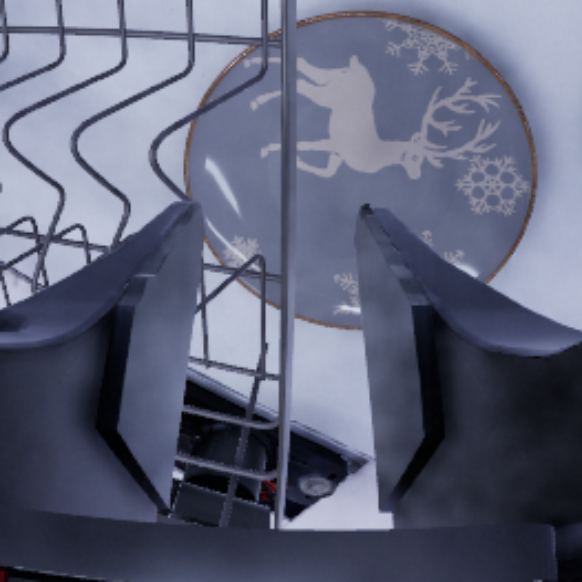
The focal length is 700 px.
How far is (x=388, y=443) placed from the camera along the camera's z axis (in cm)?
11.8

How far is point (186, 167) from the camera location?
42.0 cm

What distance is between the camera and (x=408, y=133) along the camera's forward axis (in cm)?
40.6

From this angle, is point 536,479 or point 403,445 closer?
point 536,479

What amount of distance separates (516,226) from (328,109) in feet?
0.451

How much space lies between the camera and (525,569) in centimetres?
3.1

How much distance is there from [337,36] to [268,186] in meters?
0.110

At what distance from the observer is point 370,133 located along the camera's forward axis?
0.410m

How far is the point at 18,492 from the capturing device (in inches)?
2.41

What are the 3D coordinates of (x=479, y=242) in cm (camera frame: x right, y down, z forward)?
(12.0, -2.9, 43.8)

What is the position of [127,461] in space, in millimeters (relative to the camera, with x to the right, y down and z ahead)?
(-23, 25, 99)

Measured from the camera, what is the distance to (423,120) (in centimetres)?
39.9

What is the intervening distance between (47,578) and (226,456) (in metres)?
0.523

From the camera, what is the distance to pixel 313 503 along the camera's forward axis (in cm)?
62.7

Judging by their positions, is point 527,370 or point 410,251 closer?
point 527,370

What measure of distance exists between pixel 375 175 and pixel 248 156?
0.259 feet

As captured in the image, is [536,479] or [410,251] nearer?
[536,479]
